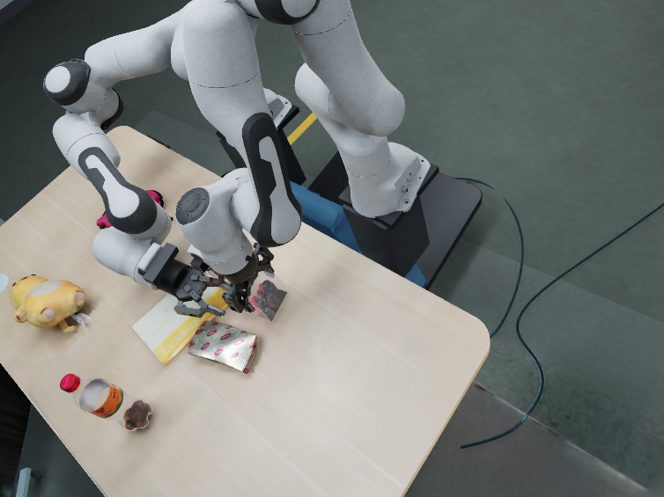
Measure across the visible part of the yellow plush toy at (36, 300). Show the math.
Physical size ≈ 18.5 cm
Opposite edges: (9, 296), (80, 308)
Size in the image = √((80 - 9)² + (308 - 296)²) = 72 px
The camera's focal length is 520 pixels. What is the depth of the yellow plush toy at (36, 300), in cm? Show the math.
Depth = focal length × physical size / size in the image = 520 × 18.5 / 72 = 133.6 cm
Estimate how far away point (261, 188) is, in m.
0.842
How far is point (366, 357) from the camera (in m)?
1.065
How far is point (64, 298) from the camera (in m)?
1.250
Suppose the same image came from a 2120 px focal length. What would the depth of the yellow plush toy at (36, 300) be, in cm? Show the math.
Depth = focal length × physical size / size in the image = 2120 × 18.5 / 72 = 544.7 cm
